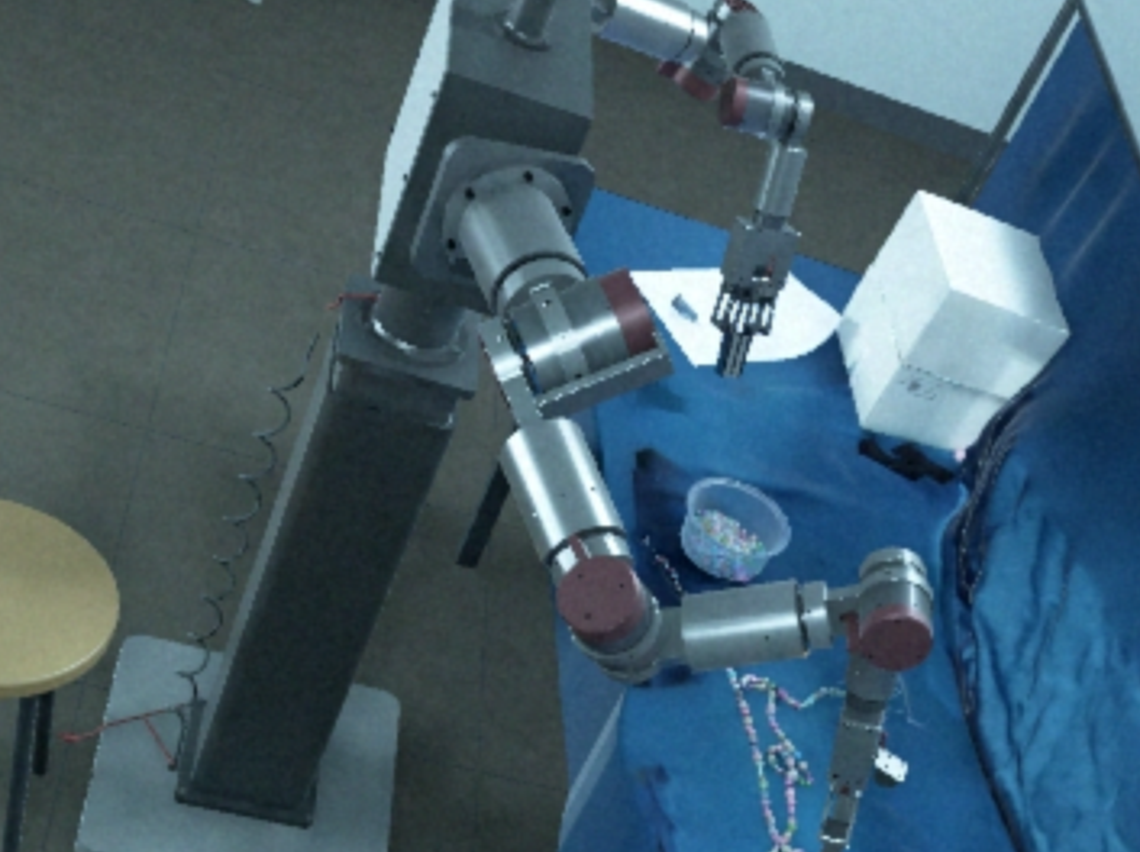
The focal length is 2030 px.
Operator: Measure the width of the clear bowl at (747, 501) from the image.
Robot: approx. 0.4 feet
